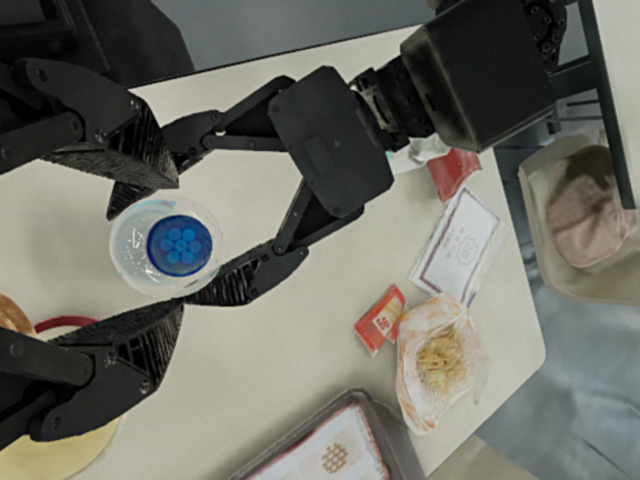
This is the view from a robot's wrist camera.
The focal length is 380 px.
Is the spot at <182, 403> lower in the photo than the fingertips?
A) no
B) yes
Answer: B
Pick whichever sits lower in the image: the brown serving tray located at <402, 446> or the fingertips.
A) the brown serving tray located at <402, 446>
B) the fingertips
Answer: A
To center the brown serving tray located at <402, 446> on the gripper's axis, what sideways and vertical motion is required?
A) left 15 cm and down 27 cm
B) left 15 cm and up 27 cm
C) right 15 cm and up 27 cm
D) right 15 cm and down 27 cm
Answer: D
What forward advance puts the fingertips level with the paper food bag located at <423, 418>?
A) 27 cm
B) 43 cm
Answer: A
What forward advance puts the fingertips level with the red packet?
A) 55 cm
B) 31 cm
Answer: B
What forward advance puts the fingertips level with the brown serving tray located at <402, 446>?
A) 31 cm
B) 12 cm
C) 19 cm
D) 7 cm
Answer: A
